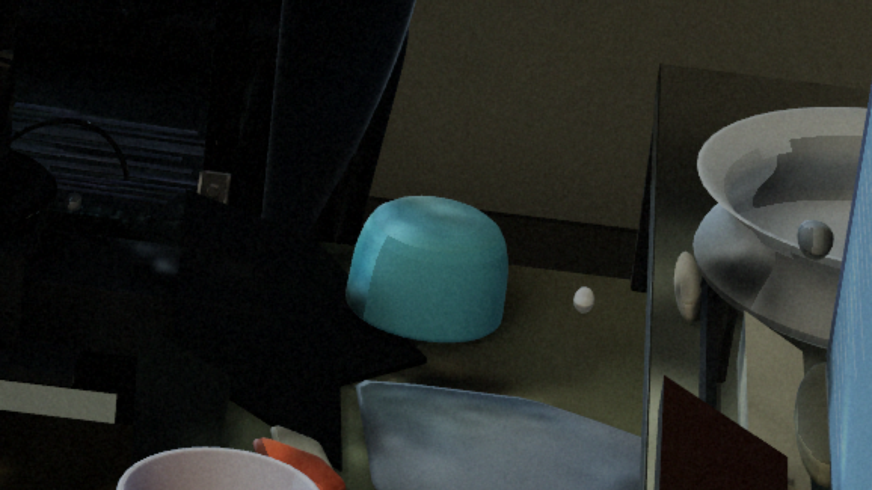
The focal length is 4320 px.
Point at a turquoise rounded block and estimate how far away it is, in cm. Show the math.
Pixel: (439, 275)
Endpoints: (353, 253), (506, 284)
Size in pixels = √((506 - 353)² + (284 - 253)²) = 156 px
Physical size ≈ 9.2 cm
Distance = focal length × physical size / size in pixels = 4320 × 9.2 / 156 = 254.8 cm
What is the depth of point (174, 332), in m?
2.49
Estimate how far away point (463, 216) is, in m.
2.54
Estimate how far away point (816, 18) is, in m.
4.33
